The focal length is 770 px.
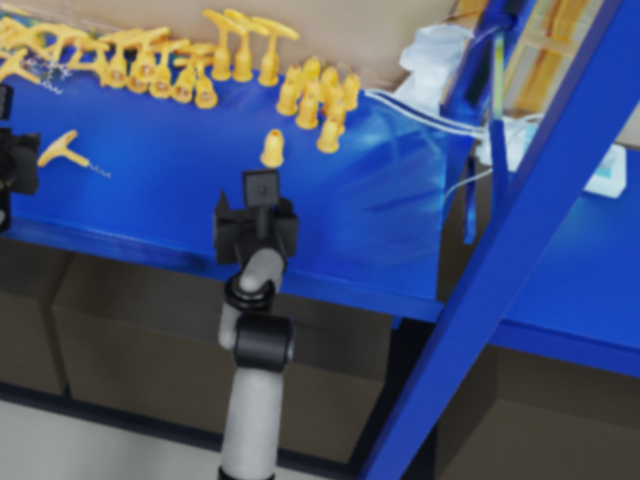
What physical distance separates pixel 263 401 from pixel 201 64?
0.639 metres

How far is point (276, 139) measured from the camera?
1.116m

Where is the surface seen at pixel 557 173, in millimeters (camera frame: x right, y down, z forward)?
(227, -64, 765)

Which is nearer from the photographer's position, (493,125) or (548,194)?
(548,194)

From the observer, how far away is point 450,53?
3.880ft

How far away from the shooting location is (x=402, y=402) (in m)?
1.191

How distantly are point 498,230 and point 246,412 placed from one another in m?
0.332

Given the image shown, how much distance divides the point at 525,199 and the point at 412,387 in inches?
16.97

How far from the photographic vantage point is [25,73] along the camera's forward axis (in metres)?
1.178

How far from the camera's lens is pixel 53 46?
1215 millimetres

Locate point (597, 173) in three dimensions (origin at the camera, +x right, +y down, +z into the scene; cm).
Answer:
(41.6, -10.0, 120.1)

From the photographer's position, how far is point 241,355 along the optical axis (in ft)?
2.661

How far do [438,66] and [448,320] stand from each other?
43.2 centimetres

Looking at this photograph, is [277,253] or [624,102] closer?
[624,102]

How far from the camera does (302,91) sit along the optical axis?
1261 mm

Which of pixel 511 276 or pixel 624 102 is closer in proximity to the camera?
pixel 624 102

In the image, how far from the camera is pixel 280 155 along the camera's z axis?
1143mm
